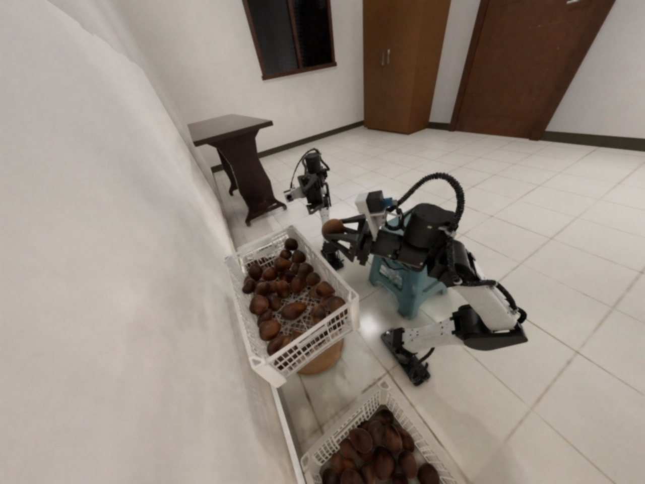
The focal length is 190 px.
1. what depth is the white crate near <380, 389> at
~57.5 centimetres.
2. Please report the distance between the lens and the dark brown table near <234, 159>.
~132.8 centimetres.
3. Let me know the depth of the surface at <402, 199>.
~32.9 centimetres.
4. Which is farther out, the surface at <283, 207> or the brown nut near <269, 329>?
The surface at <283, 207>.
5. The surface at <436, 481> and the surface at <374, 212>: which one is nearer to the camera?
The surface at <374, 212>.
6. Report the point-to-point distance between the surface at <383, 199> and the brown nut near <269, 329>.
~44.0 centimetres.
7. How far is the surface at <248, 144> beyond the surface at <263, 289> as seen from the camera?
~72.3 centimetres.
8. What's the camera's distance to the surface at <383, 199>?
~34.5 centimetres.
